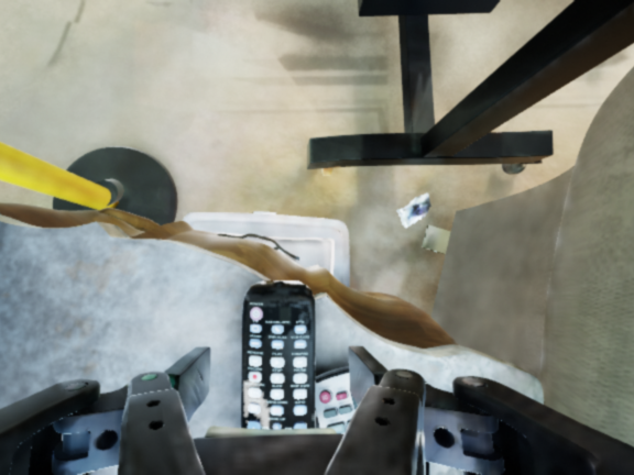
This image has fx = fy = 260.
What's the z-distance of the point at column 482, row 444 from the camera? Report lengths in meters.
It's 0.077 m away.

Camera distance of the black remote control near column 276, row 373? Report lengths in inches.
6.1 in from the camera.

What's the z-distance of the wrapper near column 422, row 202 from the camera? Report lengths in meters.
0.801 m, roughly.

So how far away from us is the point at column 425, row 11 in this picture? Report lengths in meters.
Roughly 0.725 m from the viewpoint.

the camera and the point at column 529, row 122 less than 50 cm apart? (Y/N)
N

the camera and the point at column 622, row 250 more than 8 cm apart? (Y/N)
Y

